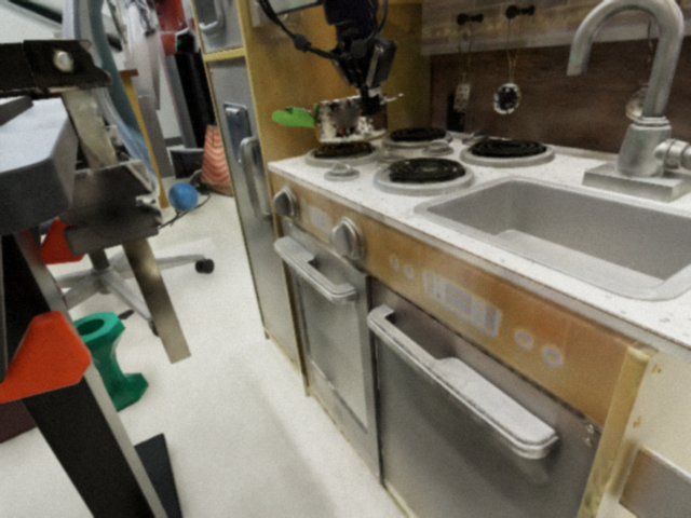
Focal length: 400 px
The camera is separated from the oven knob at <339, 239> by 51.4 centimeters.
Along the camera's viewing axis, the blue ball at <188, 199> is 221.4 centimeters out.
The picture puts the silver pot at <354, 125> at a depth of 60.1 centimeters.
Between the round hanging ornament at <499, 93> and the tap spout at <671, 35>, the nearer to the camera turns out to be the tap spout.
The actual distance between the tap spout at <671, 35> and the blue ball at <188, 199> is close to 218.1 centimeters.
Weighing the oven door at <323, 326> against pixel <432, 281> for camera distance, the nearer is pixel <432, 281>.
The depth of pixel <389, 462> is 67.5 centimeters.
Out of pixel <538, 158> and pixel <454, 304>, the one further from the camera is pixel <538, 158>.
